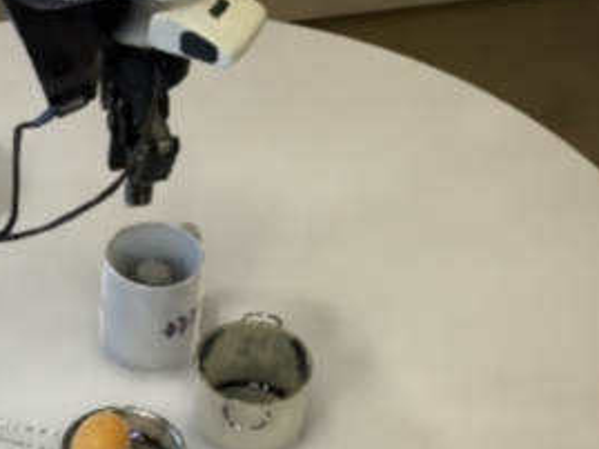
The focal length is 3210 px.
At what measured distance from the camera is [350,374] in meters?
2.664

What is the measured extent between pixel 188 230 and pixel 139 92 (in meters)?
0.230

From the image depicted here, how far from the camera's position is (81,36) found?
7.899 feet

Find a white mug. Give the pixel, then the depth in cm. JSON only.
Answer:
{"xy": [161, 338], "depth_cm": 261.7}

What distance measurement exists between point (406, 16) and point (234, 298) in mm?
1560

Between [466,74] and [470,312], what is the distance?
4.739 feet

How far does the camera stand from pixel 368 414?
2.630m

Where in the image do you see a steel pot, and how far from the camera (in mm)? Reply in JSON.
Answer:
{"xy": [234, 418], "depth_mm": 2548}

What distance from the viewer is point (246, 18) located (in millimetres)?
2412

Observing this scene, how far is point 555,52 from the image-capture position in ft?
13.784

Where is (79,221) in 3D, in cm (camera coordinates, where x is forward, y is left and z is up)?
(277.5, 19.1, 0.3)

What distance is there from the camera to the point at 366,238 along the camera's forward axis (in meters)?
2.791

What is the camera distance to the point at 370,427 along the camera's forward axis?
2.619 m

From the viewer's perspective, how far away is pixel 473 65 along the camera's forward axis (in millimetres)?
4166

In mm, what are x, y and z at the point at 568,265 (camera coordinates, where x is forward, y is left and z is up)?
(2789, -234, -36)
